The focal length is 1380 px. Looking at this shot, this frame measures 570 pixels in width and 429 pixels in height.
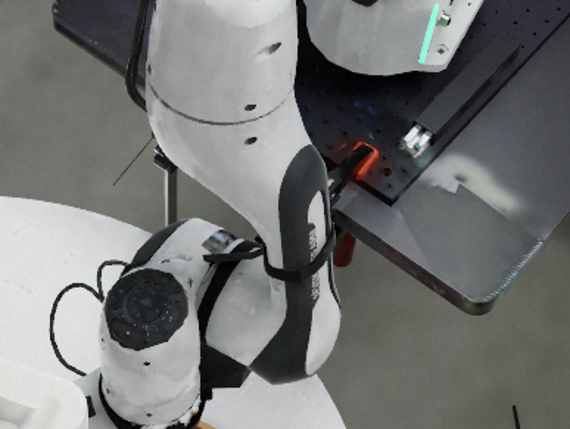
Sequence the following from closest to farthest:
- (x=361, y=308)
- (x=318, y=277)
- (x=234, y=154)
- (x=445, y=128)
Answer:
(x=234, y=154)
(x=318, y=277)
(x=445, y=128)
(x=361, y=308)

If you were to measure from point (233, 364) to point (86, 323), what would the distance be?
347 mm

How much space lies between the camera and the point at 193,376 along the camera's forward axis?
3.859 ft

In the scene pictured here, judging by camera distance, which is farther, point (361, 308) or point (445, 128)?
point (361, 308)

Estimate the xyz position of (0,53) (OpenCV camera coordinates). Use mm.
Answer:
(-573, -324, 2780)

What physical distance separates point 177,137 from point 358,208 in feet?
1.466

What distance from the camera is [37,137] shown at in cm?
266.5

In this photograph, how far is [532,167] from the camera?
1482 mm

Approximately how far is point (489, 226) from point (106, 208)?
127.2 centimetres

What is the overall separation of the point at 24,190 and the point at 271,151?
1.636 m

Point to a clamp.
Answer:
(345, 170)

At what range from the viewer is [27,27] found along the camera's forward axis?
9.271 ft

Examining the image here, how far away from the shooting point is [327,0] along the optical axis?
145.0 centimetres

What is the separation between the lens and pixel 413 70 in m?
1.479

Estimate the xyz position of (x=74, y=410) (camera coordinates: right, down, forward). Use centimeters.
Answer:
(-9.4, 8.8, 61.4)

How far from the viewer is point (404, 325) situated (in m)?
2.487

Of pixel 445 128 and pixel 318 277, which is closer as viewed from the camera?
pixel 318 277

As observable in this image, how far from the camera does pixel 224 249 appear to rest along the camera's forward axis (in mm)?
1190
